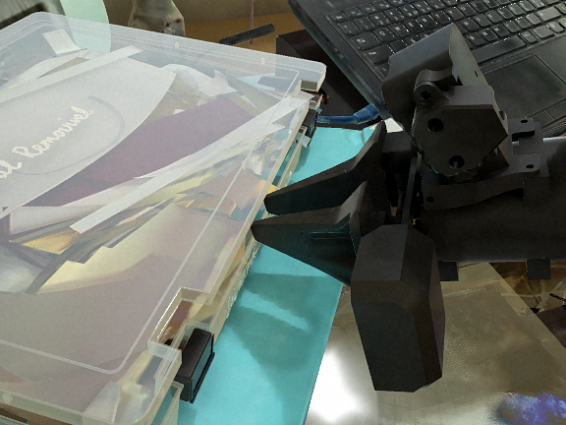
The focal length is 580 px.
### Does the clear plastic box at (146,160) fall at a range of less than 80 cm from the camera?
1) Yes
2) No
1) Yes

### Which lies at a shorter distance from the camera: the point at (278,307) or the point at (282,402)?
1) the point at (278,307)
2) the point at (282,402)
2) the point at (282,402)

### Between the point at (515,289) and the point at (424,121), which is further from where the shot was taken?
1) the point at (515,289)
2) the point at (424,121)
1) the point at (515,289)

### Which is farther from the spot the photo was taken from, the point at (508,158) or the point at (369,76)?
1) the point at (508,158)
2) the point at (369,76)
2) the point at (369,76)

### Distance of the point at (278,307) relative to the point at (424,121)?
1) 15 cm
2) 7 cm
1) 15 cm

### Range to the point at (295,274)?
1) 9 cm
2) 34 cm
3) 18 cm
4) 5 cm
2) 34 cm

